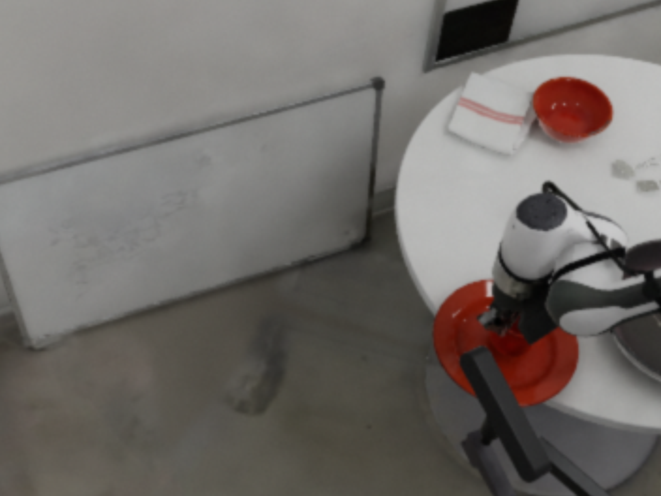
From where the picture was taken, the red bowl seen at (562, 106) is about 215 cm away.
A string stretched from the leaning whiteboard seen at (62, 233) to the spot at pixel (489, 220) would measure 101 cm.
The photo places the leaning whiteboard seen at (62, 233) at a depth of 232 cm.
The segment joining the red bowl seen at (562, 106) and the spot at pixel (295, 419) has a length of 100 cm.
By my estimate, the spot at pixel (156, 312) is 265 cm from the camera.
